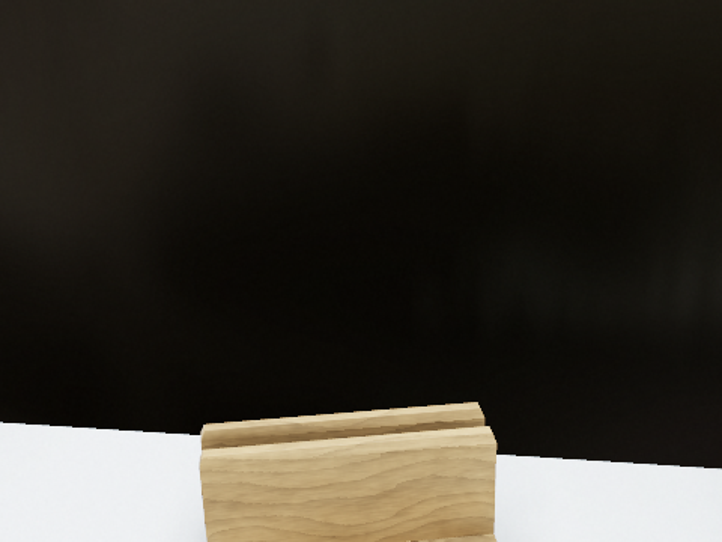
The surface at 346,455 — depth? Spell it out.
two hundred seventy millimetres
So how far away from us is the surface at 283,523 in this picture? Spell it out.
two hundred seventy-five millimetres
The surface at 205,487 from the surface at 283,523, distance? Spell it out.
twenty-five millimetres
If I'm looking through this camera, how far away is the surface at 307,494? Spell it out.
two hundred seventy-three millimetres
